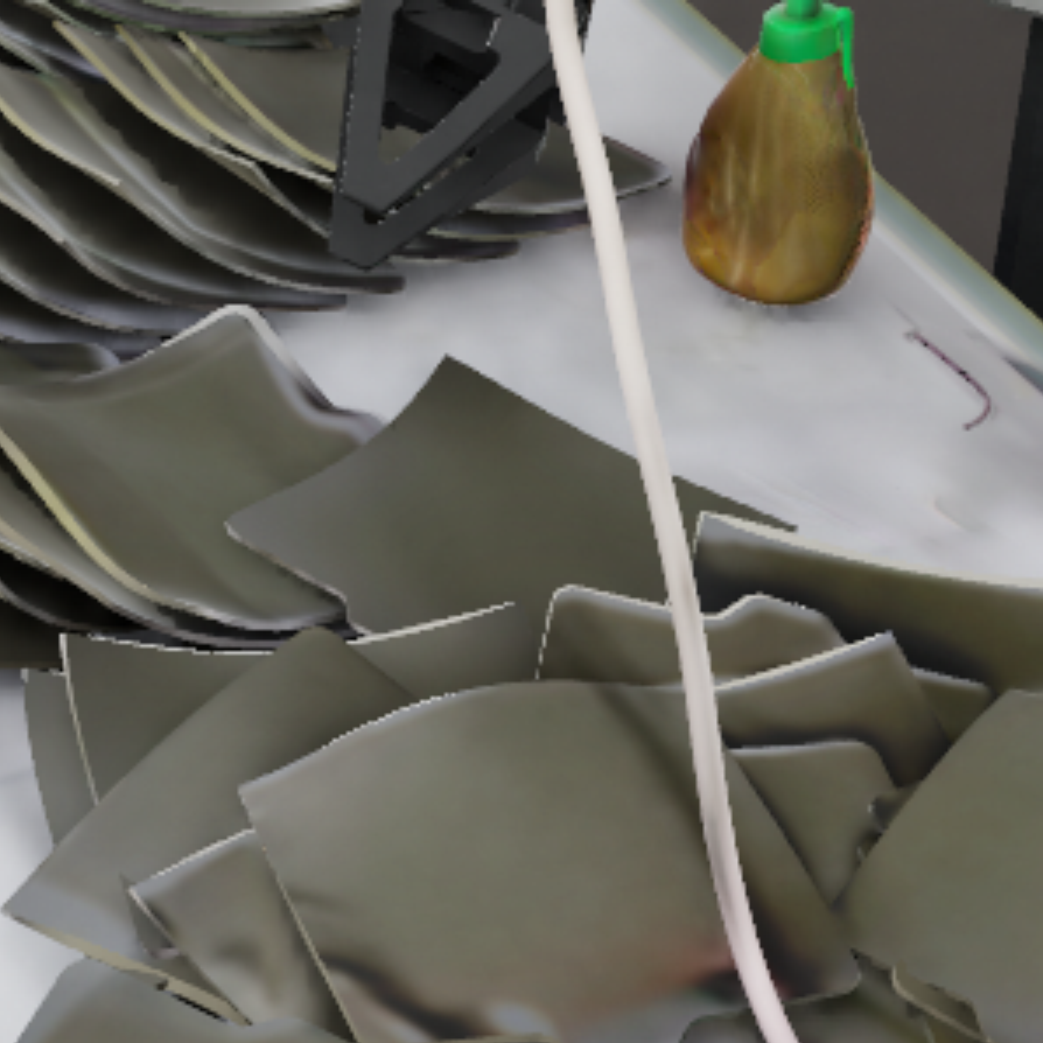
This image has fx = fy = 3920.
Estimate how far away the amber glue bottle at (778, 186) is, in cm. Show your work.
Real span ~ 8.4 cm
Edge pixels: (778, 63), (778, 307)
Span in pixels = 307 - 63 = 244 px
Distance = focal length * real span / span in pixels = 3920 * 8.4 / 244 = 135.0 cm
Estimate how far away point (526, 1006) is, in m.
0.96
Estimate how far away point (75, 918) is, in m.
1.00
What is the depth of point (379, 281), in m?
1.31
